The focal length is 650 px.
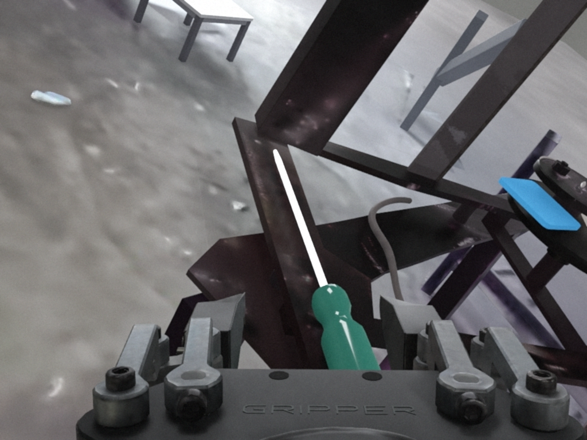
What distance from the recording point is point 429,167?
1.756 feet

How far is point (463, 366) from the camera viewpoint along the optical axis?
0.129 m

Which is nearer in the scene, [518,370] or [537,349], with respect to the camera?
[518,370]

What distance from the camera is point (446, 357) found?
0.440 ft

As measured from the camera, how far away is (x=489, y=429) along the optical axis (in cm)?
11.7

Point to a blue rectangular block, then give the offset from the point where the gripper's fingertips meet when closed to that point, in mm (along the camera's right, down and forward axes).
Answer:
[551,211], offset (180, -36, 235)

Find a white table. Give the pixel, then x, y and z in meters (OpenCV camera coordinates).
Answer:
(197,10), at (-0.273, -0.598, 1.848)

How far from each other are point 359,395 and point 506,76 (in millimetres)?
414

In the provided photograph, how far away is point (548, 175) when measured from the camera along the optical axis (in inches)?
18.82

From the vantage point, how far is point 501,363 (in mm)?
139

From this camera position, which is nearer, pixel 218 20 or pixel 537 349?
pixel 537 349

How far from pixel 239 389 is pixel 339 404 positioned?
0.83 inches

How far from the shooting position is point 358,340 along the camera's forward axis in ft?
0.977

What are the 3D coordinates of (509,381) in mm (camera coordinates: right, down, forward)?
(44, 33, 131)

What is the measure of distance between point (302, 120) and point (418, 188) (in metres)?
0.124

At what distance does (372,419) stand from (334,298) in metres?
0.199

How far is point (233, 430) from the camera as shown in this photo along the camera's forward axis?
116mm

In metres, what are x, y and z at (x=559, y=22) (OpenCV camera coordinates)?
(0.192, -0.142, 0.467)

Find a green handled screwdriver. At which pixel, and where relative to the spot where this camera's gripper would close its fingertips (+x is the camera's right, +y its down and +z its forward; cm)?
(349, 345), offset (1.9, 2.8, 5.9)

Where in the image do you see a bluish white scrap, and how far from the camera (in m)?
[55, 98], 1.438 m

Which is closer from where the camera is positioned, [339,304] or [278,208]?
[339,304]
